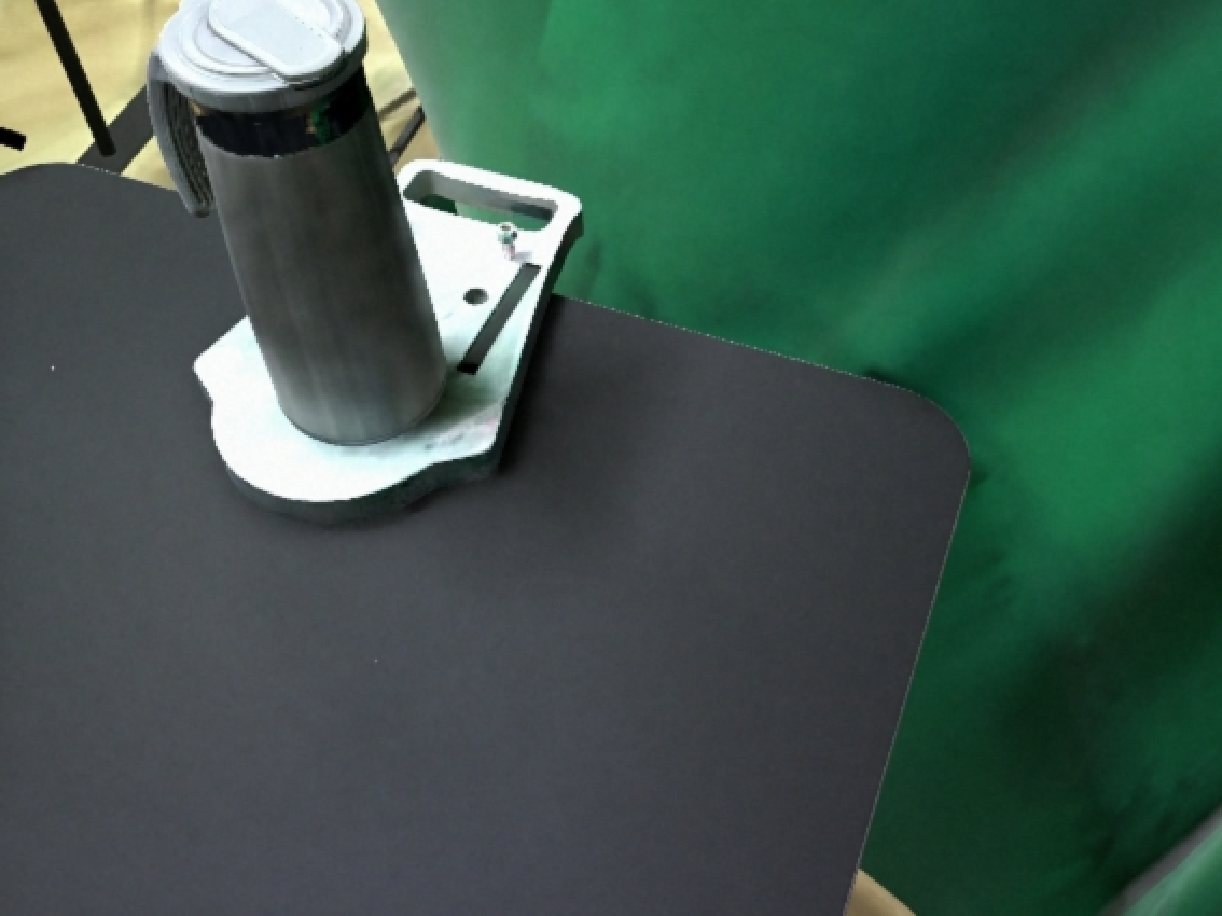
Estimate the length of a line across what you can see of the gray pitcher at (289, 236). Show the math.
Physical span ≈ 8.6 cm
Edge pixels: (228, 255), (402, 204)
Apparent span = √((402 - 228)² + (255 - 204)²) = 181 px
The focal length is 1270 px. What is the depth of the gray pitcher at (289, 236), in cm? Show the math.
Depth = focal length · physical span / apparent span = 1270 · 8.6 / 181 = 60.3 cm
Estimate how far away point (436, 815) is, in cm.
58.9
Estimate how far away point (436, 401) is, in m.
0.717
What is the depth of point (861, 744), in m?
0.612
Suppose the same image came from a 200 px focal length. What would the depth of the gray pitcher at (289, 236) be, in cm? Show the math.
Depth = focal length · physical span / apparent span = 200 · 8.6 / 181 = 9.5 cm
